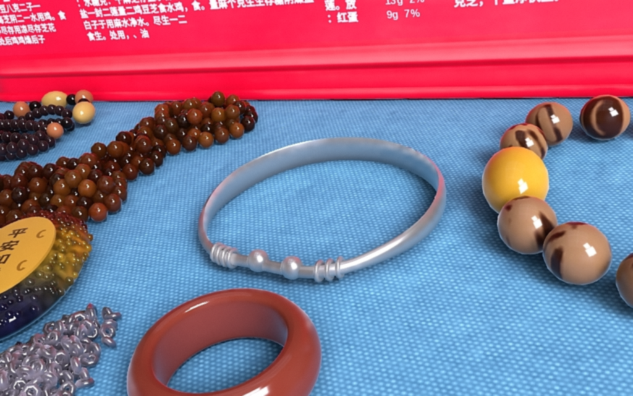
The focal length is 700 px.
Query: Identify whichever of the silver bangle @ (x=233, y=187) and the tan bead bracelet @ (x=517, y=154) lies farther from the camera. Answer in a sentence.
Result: Of the silver bangle @ (x=233, y=187) and the tan bead bracelet @ (x=517, y=154), the more remote from the camera is the silver bangle.
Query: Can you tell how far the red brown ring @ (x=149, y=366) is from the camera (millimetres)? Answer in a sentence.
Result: The estimated depth of the red brown ring @ (x=149, y=366) from the camera is 98mm.
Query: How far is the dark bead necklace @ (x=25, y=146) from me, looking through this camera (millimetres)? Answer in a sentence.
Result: The dark bead necklace @ (x=25, y=146) lies at roughly 198mm from the camera.
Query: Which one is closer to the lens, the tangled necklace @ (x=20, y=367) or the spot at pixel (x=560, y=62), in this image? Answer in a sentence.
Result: In this photo, of the tangled necklace @ (x=20, y=367) and the spot at pixel (x=560, y=62), the one closer to the camera is the tangled necklace @ (x=20, y=367).
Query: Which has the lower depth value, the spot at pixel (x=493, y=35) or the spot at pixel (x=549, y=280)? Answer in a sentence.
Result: The nearer to the camera, of the spot at pixel (x=493, y=35) and the spot at pixel (x=549, y=280), is the spot at pixel (x=549, y=280).
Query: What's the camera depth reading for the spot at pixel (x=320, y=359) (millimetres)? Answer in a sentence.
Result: From the lens, the spot at pixel (x=320, y=359) is about 100mm away.
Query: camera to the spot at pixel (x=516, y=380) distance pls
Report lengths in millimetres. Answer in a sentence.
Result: The distance between the lens and the spot at pixel (x=516, y=380) is 97mm.
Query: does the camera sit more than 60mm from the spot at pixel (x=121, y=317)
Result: Yep.
